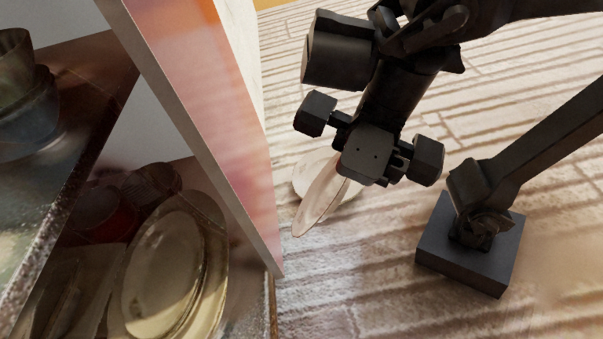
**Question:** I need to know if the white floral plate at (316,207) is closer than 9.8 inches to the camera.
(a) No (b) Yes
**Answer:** (a)

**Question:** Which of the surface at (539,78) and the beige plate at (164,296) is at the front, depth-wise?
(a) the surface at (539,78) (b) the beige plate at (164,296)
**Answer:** (b)

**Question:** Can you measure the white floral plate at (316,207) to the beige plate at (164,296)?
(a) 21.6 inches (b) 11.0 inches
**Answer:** (b)

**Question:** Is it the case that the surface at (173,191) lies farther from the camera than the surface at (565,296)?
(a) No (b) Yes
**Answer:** (b)

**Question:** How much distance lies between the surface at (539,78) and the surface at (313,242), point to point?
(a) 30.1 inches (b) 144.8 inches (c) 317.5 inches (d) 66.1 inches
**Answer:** (a)

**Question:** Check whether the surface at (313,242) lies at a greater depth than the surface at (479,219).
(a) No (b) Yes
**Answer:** (b)

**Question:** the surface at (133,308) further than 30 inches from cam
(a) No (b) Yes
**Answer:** (a)

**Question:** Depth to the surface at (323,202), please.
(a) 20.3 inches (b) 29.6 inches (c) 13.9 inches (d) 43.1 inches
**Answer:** (a)

